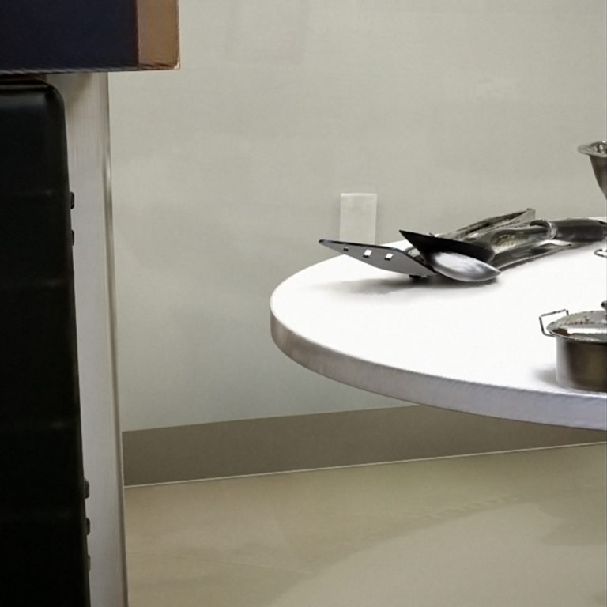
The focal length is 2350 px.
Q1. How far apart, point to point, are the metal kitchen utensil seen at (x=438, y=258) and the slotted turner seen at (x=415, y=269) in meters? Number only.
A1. 0.04

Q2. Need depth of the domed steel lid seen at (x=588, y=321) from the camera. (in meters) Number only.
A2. 1.65

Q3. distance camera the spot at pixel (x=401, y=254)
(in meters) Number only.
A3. 2.02

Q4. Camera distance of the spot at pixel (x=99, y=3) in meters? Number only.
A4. 2.02

